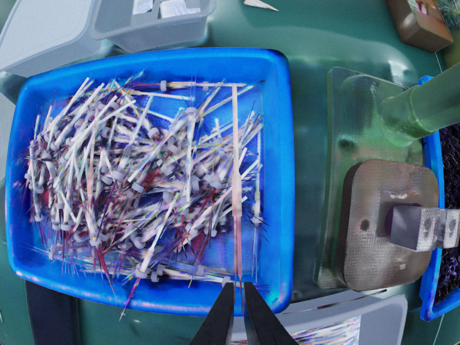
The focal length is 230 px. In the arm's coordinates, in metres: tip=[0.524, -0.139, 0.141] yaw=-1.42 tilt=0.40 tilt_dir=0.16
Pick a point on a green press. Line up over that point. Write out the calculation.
Green press: pixel (384, 210)
Going straight down, the gripper lands at: (234, 251)
Gap right in the picture ≈ 0.122 m
Gap up in the picture ≈ 0.034 m
Picture right, in the arm's axes = (cos(yaw), sin(yaw)) = (cos(-1.42), sin(-1.42)) = (0.150, -0.989)
Picture up, in the arm's axes = (-sin(yaw), cos(yaw)) = (0.989, 0.150)
Move = gap right × picture right + gap up × picture up = 0.122 × (0.150, -0.989) + 0.034 × (0.989, 0.150) = (0.052, -0.116) m
Goal = tip + move = (0.524, -0.139) + (0.052, -0.116) = (0.576, -0.255) m
Distance to move = √(0.052² + (-0.116)²) = 0.127 m
Already lined up (within 0.02 m)? 0.127 ≥ 0.02, so no
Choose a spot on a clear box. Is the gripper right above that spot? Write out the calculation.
Clear box: pixel (141, 37)
Going straight down, the gripper lands at: (234, 251)
Gap right in the picture ≈ -0.086 m
Gap up in the picture ≈ 0.191 m
Picture right, in the arm's axes = (cos(yaw), sin(yaw)) = (cos(-1.42), sin(-1.42)) = (0.150, -0.989)
Picture up, in the arm's axes = (-sin(yaw), cos(yaw)) = (0.989, 0.150)
Move = gap right × picture right + gap up × picture up = -0.086 × (0.150, -0.989) + 0.191 × (0.989, 0.150) = (0.176, 0.114) m
Goal = tip + move = (0.524, -0.139) + (0.176, 0.114) = (0.700, -0.025) m
Distance to move = √(0.176² + 0.114²) = 0.210 m
Lined up (within 0.02 m)? 0.210 ≥ 0.02, so no
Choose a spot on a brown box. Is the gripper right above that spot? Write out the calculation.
Brown box: pixel (414, 22)
Going straight down, the gripper lands at: (234, 251)
Gap right in the picture ≈ 0.220 m
Gap up in the picture ≈ 0.247 m
Picture right, in the arm's axes = (cos(yaw), sin(yaw)) = (cos(-1.42), sin(-1.42)) = (0.150, -0.989)
Picture up, in the arm's axes = (-sin(yaw), cos(yaw)) = (0.989, 0.150)
Move = gap right × picture right + gap up × picture up = 0.220 × (0.150, -0.989) + 0.247 × (0.989, 0.150) = (0.277, -0.181) m
Goal = tip + move = (0.524, -0.139) + (0.277, -0.181) = (0.801, -0.320) m
Distance to move = √(0.277² + (-0.181)²) = 0.331 m
Lined up (within 0.02 m)? 0.331 ≥ 0.02, so no
